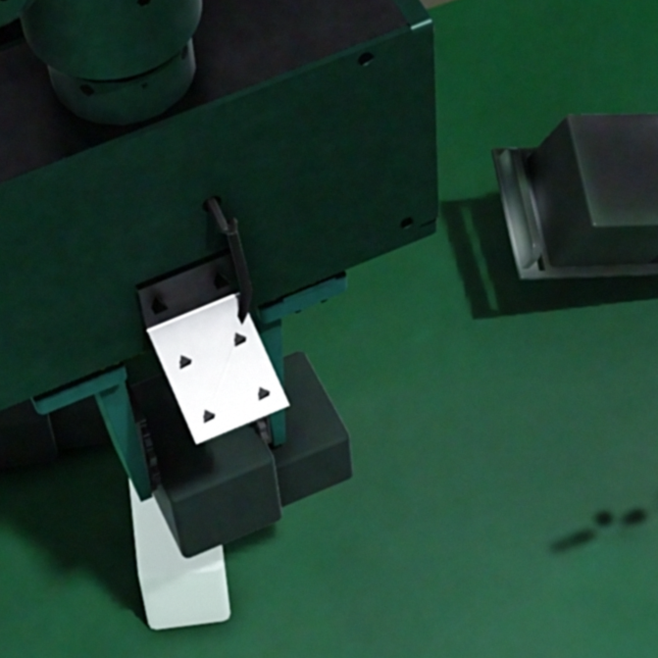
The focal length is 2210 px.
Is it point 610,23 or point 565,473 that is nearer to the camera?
point 565,473

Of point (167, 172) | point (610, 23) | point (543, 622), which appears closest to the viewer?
point (167, 172)

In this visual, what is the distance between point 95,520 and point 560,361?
0.191 meters

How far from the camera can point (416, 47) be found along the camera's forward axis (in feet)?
1.818

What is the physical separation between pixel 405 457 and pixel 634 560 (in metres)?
0.094

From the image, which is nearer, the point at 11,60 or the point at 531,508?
the point at 11,60

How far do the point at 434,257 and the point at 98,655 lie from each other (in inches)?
8.46

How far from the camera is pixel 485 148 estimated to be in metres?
0.919

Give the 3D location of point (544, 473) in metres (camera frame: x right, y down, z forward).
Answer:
(0.081, 0.054, 0.836)

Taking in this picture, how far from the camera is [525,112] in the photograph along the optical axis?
3.049ft

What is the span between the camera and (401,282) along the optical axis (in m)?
0.884

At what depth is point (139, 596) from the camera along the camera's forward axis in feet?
2.659

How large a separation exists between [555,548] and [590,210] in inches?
5.02

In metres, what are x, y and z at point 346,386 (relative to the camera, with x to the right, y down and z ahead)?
(0.007, 0.022, 0.858)

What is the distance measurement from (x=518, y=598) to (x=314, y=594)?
75 mm

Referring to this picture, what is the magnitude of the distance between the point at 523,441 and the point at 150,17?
0.375m

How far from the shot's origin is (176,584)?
773 mm

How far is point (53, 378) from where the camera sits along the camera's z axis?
59.4 centimetres

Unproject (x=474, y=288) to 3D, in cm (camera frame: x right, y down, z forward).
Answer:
(5.8, -1.6, 88.2)

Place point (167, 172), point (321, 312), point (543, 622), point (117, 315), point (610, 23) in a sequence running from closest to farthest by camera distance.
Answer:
point (167, 172) → point (117, 315) → point (543, 622) → point (321, 312) → point (610, 23)

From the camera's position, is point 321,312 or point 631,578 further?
point 321,312

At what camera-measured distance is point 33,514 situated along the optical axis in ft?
2.723

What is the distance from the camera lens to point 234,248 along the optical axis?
577 millimetres
